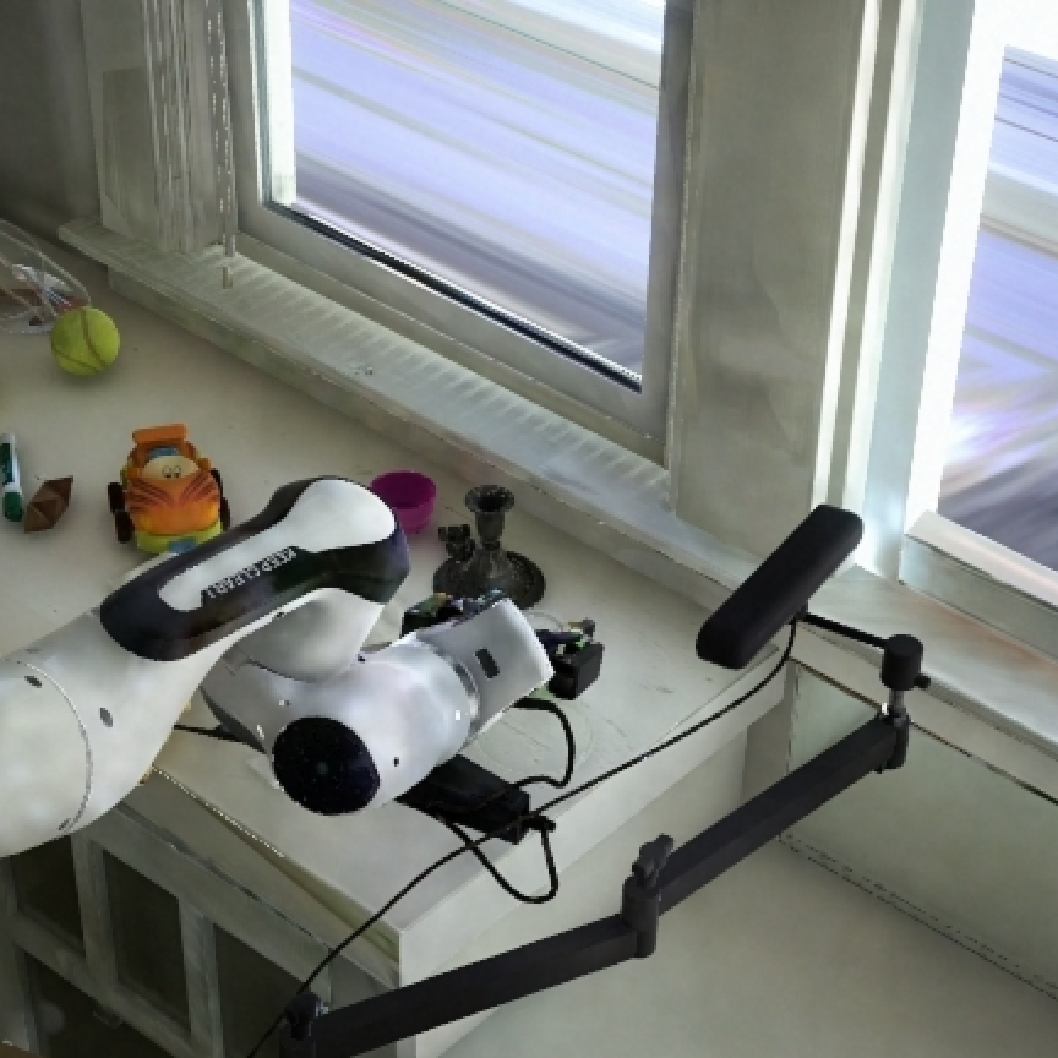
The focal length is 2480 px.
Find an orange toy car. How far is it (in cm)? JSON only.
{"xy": [172, 486], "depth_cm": 209.0}
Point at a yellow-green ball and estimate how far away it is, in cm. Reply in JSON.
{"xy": [82, 344], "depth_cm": 228.9}
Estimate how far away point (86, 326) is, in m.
2.292
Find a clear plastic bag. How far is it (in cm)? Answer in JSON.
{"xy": [15, 270], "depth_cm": 232.6}
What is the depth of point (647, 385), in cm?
207.0
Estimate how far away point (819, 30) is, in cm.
170.9
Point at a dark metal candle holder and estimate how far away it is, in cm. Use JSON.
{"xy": [478, 566], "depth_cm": 205.5}
